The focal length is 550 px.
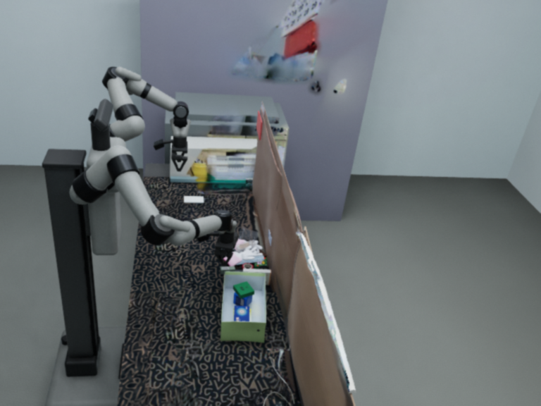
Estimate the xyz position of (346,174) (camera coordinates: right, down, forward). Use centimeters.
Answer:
(52.7, -19.7, 376.4)

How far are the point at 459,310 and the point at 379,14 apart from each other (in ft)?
5.977

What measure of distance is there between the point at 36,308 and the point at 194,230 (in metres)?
1.636

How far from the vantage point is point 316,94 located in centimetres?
341.1

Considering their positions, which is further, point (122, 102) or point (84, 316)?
point (84, 316)

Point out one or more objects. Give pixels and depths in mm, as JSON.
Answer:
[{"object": "pink white glove", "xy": [244, 254], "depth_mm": 2254}, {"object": "green small carton", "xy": [249, 291], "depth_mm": 2012}]

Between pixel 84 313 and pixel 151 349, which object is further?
pixel 84 313

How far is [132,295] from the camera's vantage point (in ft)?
6.686

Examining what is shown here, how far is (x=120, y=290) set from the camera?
312.2 centimetres

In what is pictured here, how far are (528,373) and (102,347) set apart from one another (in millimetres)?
2204

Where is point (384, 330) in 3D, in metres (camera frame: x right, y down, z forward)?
(0.644, 0.720, 3.073)

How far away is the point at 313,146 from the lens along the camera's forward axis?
3612 millimetres

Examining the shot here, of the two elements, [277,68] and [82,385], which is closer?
[82,385]

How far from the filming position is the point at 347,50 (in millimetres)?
3284

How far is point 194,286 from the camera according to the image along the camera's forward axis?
6.946 feet

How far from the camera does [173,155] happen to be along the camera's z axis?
2289 millimetres

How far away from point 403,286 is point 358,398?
0.964 metres

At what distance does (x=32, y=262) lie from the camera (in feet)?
10.628
